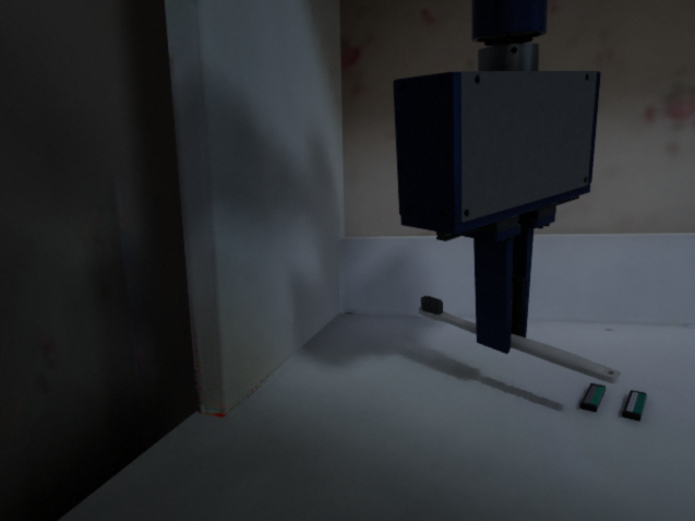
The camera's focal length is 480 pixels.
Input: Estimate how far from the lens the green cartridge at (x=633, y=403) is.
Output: 31.6 cm
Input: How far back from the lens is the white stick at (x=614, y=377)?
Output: 28.1 cm
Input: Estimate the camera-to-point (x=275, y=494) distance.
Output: 25.0 cm
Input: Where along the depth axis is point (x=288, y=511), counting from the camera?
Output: 23.6 cm
